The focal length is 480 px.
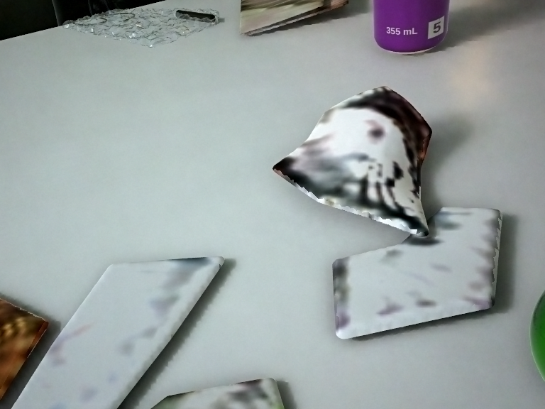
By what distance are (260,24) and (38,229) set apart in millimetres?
323

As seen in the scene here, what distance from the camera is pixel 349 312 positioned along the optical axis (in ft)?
0.769

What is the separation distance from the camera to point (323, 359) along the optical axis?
0.226 metres

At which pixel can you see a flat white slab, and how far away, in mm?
(451,268), 242 mm

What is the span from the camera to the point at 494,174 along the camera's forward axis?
0.302 metres

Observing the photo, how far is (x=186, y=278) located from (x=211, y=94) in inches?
8.82

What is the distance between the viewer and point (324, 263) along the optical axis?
27.0 centimetres

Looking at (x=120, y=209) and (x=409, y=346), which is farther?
(x=120, y=209)

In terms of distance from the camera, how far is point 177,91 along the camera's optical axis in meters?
0.460

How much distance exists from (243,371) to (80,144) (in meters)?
0.272

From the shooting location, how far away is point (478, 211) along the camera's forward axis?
0.267 m

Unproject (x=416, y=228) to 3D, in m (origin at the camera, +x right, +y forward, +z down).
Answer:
(0.077, 0.259, 0.013)

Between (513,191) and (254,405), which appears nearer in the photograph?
(254,405)

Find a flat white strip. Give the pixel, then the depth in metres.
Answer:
[140,315], 0.256 metres

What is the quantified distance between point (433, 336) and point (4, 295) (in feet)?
0.811

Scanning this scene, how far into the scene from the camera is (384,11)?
41.9 centimetres

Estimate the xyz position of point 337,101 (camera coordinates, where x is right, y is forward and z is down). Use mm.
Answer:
(53, 398, -84)

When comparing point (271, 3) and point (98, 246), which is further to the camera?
point (271, 3)

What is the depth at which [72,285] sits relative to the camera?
0.290 meters

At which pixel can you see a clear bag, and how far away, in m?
[140,29], 0.578 m
